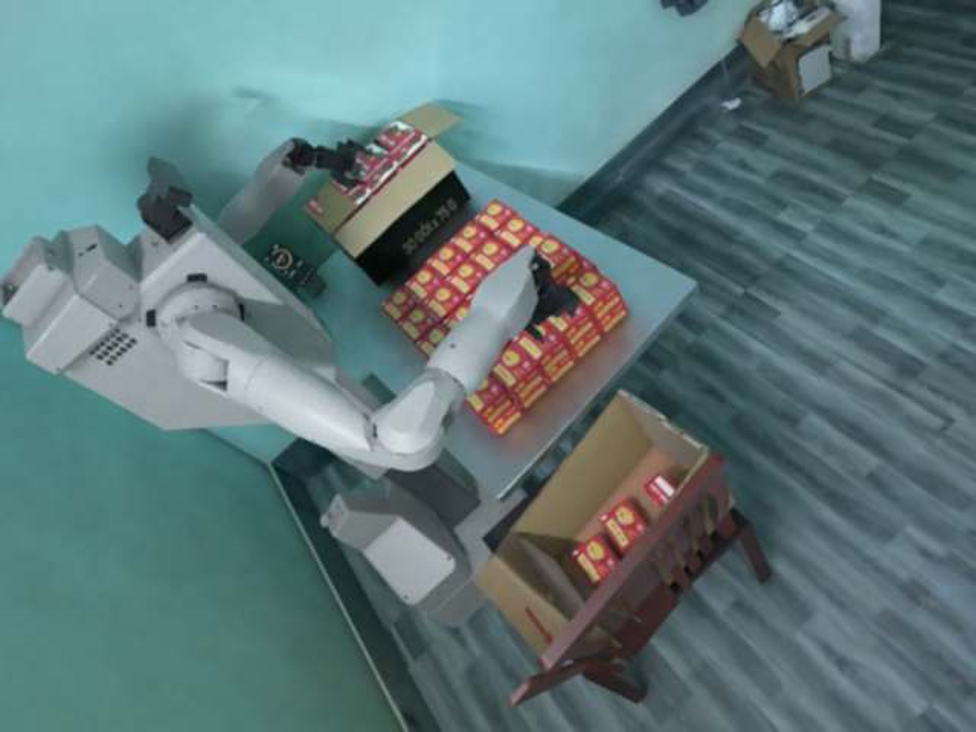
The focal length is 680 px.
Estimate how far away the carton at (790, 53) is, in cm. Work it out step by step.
Real size: about 38.0 cm
Edges: (741, 42), (832, 63)
Apparent size = sqrt((832 - 741)^2 + (63 - 42)^2) = 93 px
Depth = focal length * real size / apparent size = 680 * 38.0 / 93 = 277.8 cm
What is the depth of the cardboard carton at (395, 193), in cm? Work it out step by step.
Real size: about 43.4 cm
Edges: (339, 248), (442, 148)
Apparent size = sqrt((442 - 339)^2 + (248 - 148)^2) = 144 px
Depth = focal length * real size / apparent size = 680 * 43.4 / 144 = 204.9 cm
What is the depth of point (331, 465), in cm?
305.4
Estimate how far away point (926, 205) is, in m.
2.444
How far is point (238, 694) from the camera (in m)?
1.524
